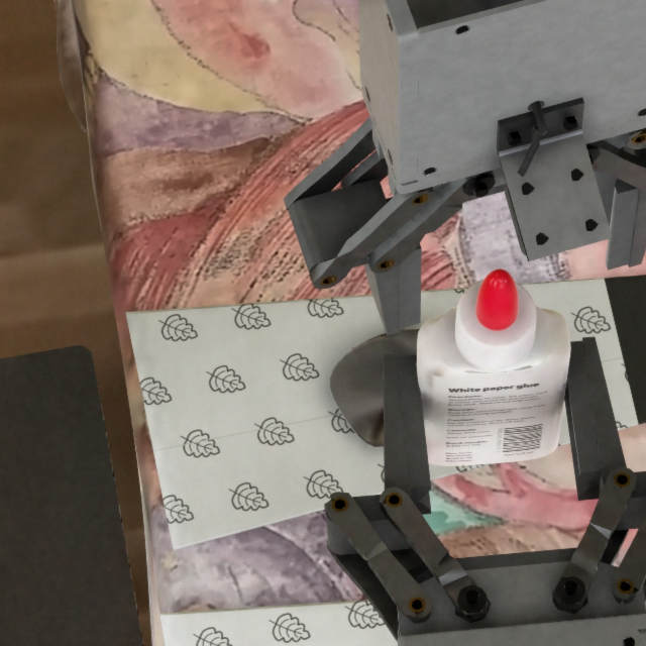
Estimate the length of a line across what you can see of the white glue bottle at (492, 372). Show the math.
Actual size ≈ 5.5 cm
Endpoints: (417, 372), (568, 372)
Size in pixels = 568 − 417 = 151 px
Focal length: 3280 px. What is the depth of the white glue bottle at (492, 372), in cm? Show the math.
Distance from the camera = focal length × actual size / size in pixels = 3280 × 5.5 / 151 = 119.5 cm
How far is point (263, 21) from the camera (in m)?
1.495
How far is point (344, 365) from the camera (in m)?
1.415
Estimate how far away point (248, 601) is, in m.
1.378
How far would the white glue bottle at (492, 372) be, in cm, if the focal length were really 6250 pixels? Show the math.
Distance from the camera = focal length × actual size / size in pixels = 6250 × 5.5 / 151 = 227.6 cm
